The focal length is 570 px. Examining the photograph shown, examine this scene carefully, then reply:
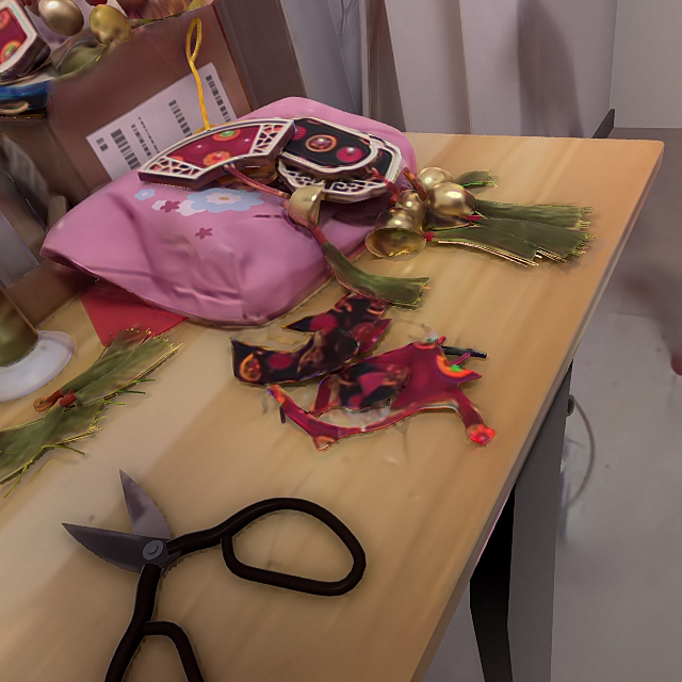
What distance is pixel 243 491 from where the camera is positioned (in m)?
0.274

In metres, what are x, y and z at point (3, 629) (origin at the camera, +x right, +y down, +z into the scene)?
(-0.149, 0.127, 0.250)

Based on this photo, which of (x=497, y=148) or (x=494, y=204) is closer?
(x=494, y=204)

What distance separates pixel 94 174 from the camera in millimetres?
415

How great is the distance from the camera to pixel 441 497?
247mm

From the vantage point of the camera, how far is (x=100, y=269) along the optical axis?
388 millimetres

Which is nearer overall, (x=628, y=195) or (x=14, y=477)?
(x=14, y=477)

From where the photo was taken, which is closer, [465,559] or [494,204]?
[465,559]

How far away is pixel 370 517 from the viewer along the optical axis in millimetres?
248

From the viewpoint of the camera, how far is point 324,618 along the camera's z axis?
221 millimetres

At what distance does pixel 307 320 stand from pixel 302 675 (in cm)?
19.9

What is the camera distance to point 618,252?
0.347 m

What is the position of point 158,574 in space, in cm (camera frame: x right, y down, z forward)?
(-7.9, 10.1, 24.5)

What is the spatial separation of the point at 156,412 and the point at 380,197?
0.205 meters

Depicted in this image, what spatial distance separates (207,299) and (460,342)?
0.521 feet

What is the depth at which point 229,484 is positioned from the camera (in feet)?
0.915

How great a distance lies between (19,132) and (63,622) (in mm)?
335
